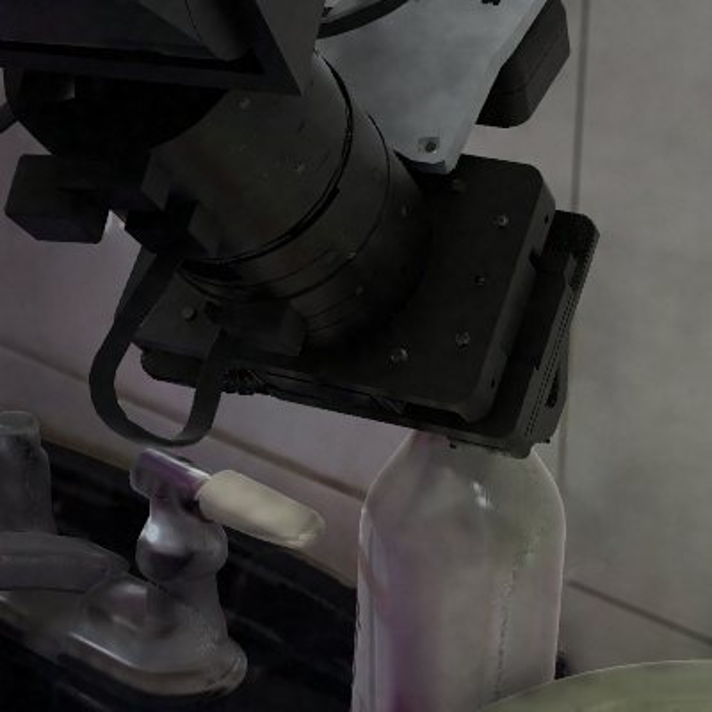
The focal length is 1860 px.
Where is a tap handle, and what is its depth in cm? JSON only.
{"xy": [161, 476], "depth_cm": 67.8}
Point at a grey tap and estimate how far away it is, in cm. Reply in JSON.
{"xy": [91, 598], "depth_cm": 70.7}
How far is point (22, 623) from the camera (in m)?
0.719
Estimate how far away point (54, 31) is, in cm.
31.5
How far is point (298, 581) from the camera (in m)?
0.726
